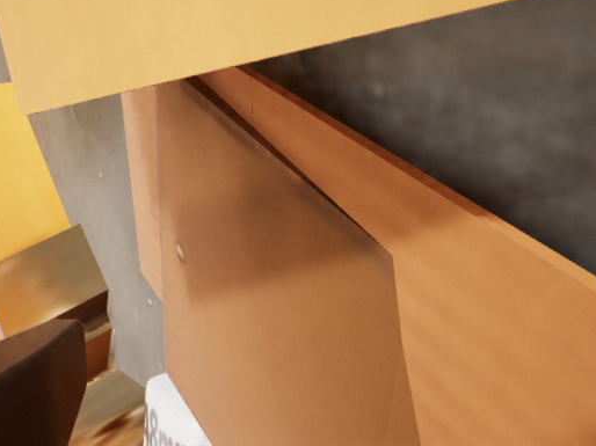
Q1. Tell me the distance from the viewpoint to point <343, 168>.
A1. 0.155 m

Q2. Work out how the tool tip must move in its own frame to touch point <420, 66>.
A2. Right 0.011 m, up 0.034 m and forward 0.062 m

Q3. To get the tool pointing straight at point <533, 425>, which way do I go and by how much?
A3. Right 0.024 m and down 0.015 m

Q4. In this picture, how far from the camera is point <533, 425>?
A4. 0.120 m

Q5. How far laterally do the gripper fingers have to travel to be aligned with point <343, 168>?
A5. Left 0.005 m

